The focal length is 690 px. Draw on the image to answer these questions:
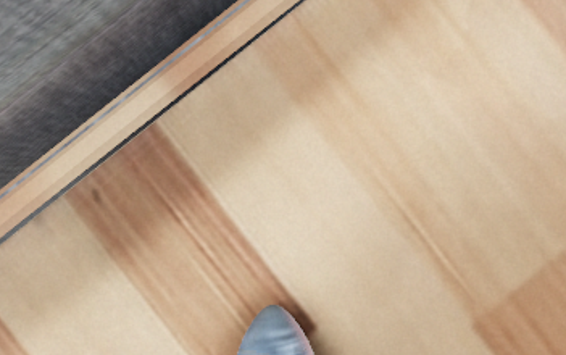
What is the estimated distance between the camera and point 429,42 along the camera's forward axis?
177 mm

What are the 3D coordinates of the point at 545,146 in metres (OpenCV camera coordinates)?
(0.066, -0.008, 0.178)

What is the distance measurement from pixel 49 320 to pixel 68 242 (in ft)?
0.066

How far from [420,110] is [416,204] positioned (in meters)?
0.024

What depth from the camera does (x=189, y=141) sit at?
0.176 m

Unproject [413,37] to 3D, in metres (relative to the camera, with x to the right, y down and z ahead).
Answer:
(0.033, -0.036, 0.177)

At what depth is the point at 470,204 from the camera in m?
0.177

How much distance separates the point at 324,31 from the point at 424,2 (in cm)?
2.7

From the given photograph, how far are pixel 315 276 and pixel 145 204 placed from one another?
0.153 feet

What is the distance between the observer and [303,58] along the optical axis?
0.578 feet

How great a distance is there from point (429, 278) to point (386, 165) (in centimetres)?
3.0

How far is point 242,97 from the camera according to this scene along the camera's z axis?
0.577ft

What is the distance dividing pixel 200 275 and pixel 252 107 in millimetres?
44

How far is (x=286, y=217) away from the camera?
176 mm

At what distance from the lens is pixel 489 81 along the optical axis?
6.98 inches

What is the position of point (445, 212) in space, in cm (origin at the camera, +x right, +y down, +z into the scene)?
(4.1, 0.9, 17.7)

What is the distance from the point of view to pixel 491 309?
178mm

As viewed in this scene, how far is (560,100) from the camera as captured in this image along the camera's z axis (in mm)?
178
